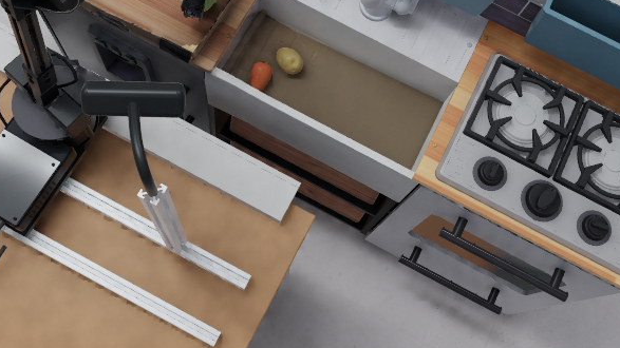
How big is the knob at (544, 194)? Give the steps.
Physical size ≈ 4.8 cm
Edges: (537, 216), (548, 183)
Apparent size = √((548 - 537)² + (216 - 183)²) = 35 px
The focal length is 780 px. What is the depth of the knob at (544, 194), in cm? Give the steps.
Distance = focal length · physical size / apparent size = 780 · 4.8 / 35 = 107.0 cm
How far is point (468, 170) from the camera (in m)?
1.08
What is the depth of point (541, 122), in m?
1.11
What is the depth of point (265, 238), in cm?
104.9
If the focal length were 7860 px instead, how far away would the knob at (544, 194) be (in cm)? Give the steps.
Distance = focal length · physical size / apparent size = 7860 · 4.8 / 35 = 1077.9 cm
